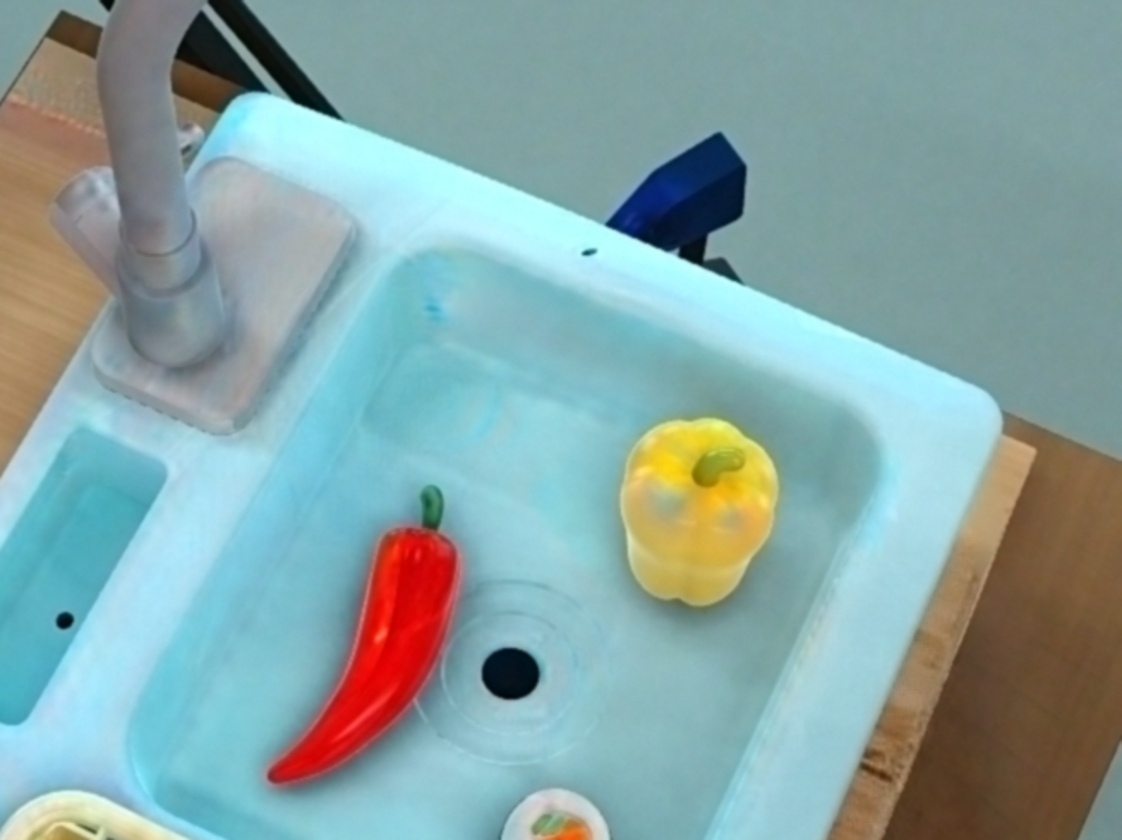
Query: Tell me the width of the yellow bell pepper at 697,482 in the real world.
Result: 4.5cm
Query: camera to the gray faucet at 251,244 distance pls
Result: 82.3cm
